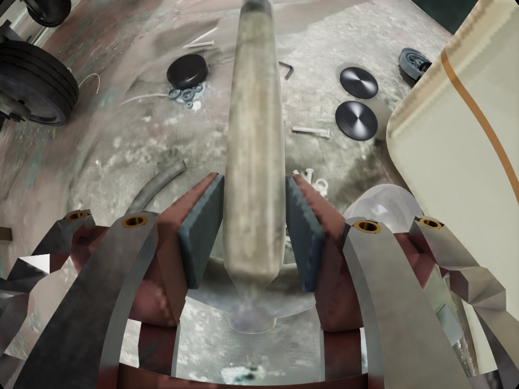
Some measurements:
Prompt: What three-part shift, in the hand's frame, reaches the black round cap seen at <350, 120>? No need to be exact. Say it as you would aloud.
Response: nine centimetres to the right, four centimetres up and eleven centimetres forward

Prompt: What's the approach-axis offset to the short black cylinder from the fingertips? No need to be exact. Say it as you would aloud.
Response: thirteen centimetres

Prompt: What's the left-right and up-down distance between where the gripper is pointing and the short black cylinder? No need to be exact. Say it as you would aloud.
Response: seven centimetres to the left and nine centimetres up

